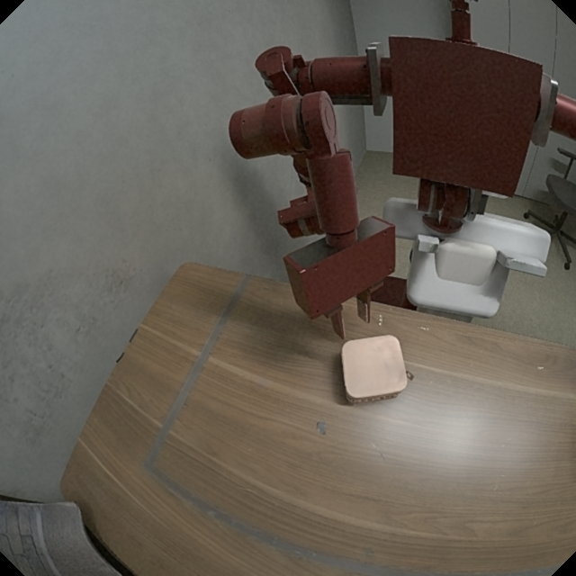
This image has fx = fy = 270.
* **nearest pick (the pink jewelry box seen at (373, 365), the point at (204, 38)):** pink jewelry box seen at (373, 365)
* **estimated depth of the point at (258, 560) (inches):** 10.6
* **lens-to-point at (499, 484) distance (inches):** 10.0
* **3D dist the pink jewelry box seen at (373, 365) to the point at (357, 331) (inches):** 4.2
* **the point at (328, 569) z-depth (inches):** 9.6
* **camera depth of the point at (357, 331) (inches):** 19.3
* **dist the point at (282, 430) to the point at (204, 38) (inches):** 38.7
